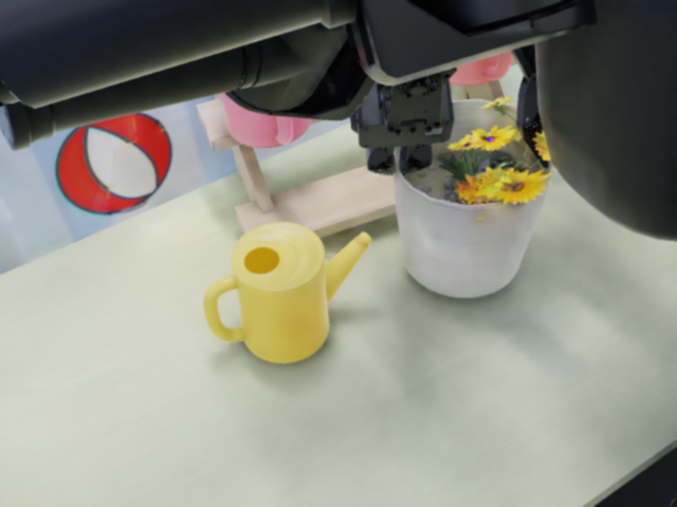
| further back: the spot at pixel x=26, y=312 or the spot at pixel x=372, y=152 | spot at pixel x=26, y=312 |
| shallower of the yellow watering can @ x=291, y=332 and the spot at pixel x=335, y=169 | yellow watering can @ x=291, y=332 |
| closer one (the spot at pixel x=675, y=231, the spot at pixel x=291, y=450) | spot at pixel x=675, y=231 |
